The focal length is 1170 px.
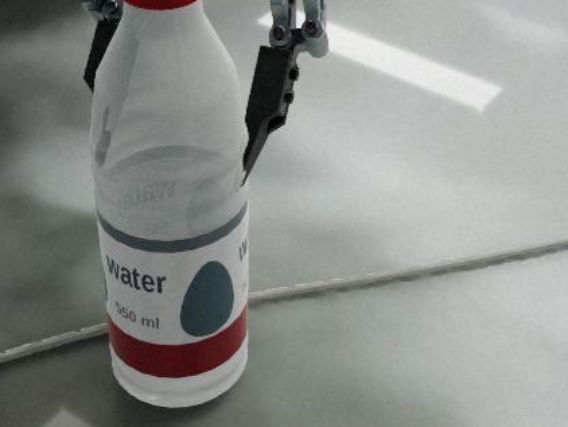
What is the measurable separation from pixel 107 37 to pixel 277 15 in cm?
7.2

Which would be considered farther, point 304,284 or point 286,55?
point 304,284

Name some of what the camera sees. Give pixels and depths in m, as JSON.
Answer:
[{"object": "water bottle", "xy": [178, 255], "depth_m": 0.469}]

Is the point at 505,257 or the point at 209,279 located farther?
the point at 505,257

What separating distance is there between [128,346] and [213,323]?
0.040m

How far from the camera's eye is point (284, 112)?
483 mm

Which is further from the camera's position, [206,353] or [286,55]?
[206,353]

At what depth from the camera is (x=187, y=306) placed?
487mm

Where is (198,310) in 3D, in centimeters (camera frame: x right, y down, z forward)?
(-3.6, 4.1, 49.1)

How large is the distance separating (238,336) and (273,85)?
119 mm

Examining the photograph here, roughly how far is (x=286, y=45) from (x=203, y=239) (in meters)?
0.085

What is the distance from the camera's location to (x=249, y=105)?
18.51 inches

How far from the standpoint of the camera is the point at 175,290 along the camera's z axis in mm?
480

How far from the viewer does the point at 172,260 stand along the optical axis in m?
0.470

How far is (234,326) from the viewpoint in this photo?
0.514 meters

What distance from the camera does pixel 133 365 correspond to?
515 millimetres

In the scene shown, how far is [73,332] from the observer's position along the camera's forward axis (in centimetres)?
56.5

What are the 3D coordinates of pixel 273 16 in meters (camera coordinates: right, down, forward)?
(-0.004, -0.079, 0.473)
